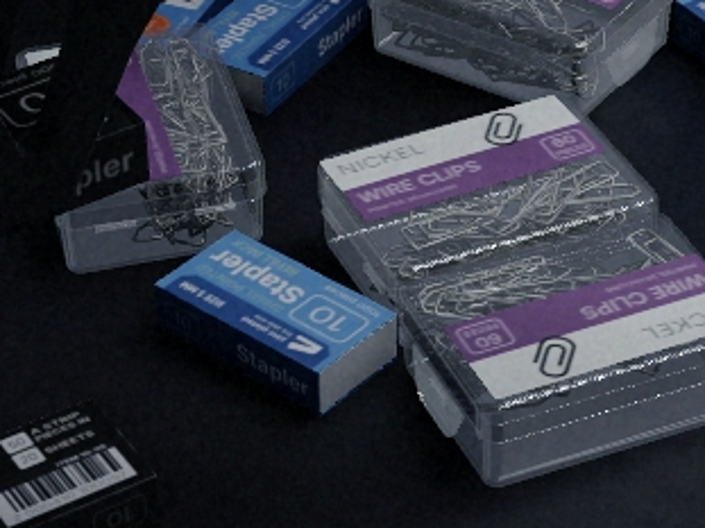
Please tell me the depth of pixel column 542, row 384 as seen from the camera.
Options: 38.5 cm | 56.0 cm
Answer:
56.0 cm
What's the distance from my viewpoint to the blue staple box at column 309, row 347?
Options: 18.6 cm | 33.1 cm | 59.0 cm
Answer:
59.0 cm
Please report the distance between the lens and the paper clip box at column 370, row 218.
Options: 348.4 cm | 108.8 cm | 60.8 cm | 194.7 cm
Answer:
60.8 cm
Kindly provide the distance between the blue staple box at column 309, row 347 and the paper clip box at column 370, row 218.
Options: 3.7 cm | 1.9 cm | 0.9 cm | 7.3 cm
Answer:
3.7 cm
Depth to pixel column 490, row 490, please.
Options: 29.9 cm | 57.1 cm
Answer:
57.1 cm
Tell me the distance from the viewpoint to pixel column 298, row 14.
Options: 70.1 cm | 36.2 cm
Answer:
70.1 cm
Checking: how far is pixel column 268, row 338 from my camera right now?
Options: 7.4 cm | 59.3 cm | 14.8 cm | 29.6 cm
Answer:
59.3 cm
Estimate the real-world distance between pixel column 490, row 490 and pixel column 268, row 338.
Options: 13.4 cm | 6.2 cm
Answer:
6.2 cm
